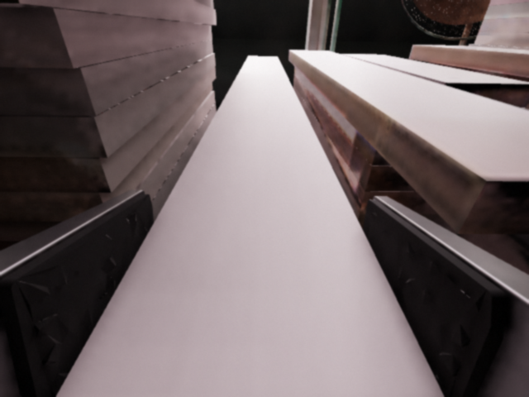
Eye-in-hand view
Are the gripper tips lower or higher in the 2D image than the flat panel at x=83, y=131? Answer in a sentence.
In the 2D image, the gripper tips appear lower than the flat panel at x=83, y=131.
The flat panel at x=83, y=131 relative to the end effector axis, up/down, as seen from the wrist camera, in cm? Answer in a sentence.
Go 2.9 centimeters up.
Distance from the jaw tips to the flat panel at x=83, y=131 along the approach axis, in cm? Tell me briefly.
Around 4.1 centimeters forward.
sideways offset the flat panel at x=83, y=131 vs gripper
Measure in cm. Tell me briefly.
For the flat panel at x=83, y=131: 7.4 centimeters to the left.
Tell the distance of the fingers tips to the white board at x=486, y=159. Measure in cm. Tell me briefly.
Around 7.3 centimeters to the white board at x=486, y=159.
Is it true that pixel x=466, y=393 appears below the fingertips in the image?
Yes.
